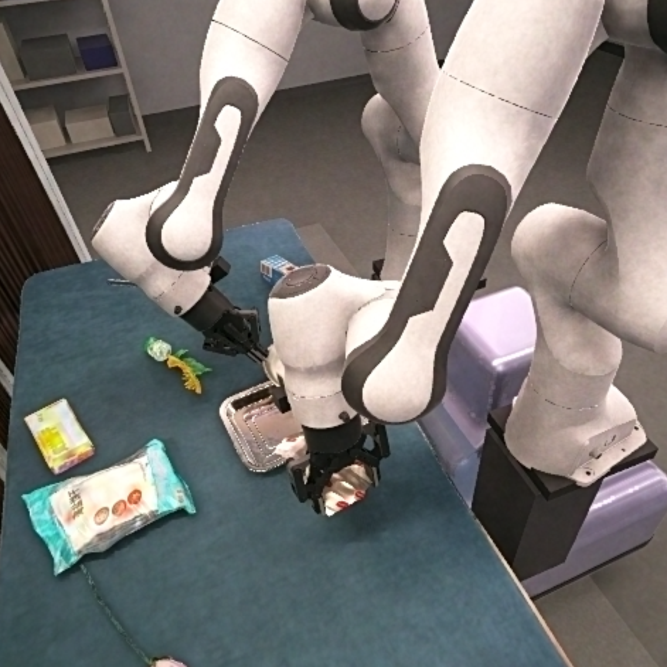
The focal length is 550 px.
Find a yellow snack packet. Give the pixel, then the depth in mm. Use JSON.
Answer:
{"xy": [57, 439], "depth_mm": 953}

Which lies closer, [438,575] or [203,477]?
[438,575]

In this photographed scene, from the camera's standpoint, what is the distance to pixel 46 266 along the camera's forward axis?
5.803 feet

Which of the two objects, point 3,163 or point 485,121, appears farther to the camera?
point 3,163

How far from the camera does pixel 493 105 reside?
435 mm

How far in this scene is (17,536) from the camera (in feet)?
2.77

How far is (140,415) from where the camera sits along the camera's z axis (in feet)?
3.31

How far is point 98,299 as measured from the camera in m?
1.28

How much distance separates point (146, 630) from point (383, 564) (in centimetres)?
32.7

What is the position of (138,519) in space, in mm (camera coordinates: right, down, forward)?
(-289, 274, 815)

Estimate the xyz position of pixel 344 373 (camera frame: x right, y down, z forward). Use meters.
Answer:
(0.011, 0.038, 0.519)

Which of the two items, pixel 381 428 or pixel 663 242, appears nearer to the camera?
pixel 663 242

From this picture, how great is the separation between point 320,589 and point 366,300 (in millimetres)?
427

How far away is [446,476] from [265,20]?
0.70 m

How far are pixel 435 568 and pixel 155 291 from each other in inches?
22.57

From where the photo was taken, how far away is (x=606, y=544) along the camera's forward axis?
122.5 cm

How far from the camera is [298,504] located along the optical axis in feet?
2.80

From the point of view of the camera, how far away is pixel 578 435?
786mm
